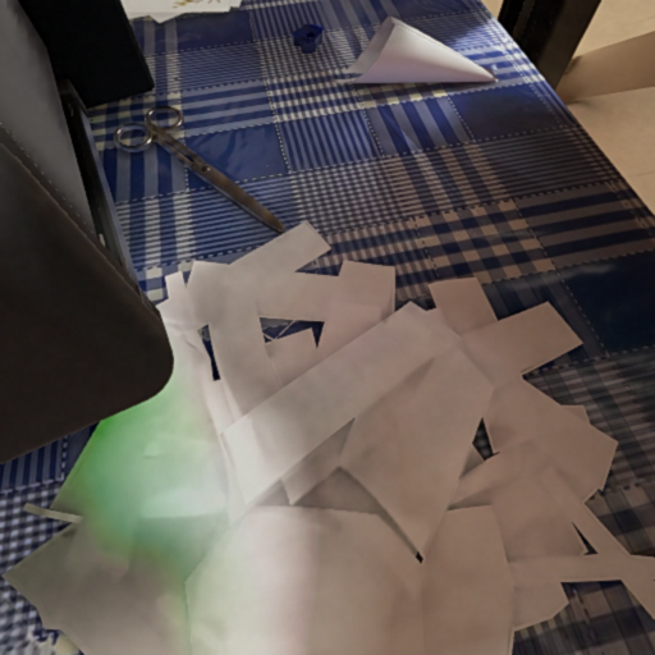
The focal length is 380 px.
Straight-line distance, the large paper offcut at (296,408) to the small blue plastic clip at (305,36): fourteen inches.
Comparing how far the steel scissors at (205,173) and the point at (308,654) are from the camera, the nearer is the point at (308,654).
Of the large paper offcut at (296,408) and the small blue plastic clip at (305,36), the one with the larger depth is the small blue plastic clip.
